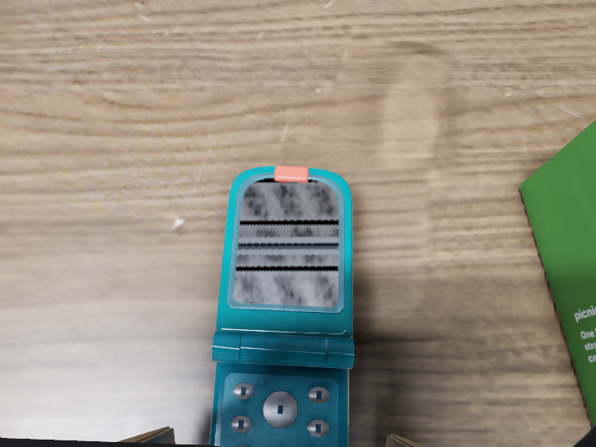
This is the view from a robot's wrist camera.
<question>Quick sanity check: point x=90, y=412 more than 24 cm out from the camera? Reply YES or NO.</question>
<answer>NO</answer>
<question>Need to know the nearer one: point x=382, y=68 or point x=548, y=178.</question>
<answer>point x=548, y=178</answer>
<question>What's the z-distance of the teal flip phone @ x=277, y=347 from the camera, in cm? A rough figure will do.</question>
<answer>15 cm</answer>
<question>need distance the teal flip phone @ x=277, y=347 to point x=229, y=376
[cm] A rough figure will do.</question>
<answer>2 cm</answer>
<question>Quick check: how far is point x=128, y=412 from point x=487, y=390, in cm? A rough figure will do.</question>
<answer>14 cm</answer>
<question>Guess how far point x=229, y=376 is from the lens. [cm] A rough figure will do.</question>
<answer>16 cm</answer>
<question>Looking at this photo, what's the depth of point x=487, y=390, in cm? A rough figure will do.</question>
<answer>18 cm</answer>
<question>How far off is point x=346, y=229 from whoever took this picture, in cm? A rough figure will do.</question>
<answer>17 cm</answer>
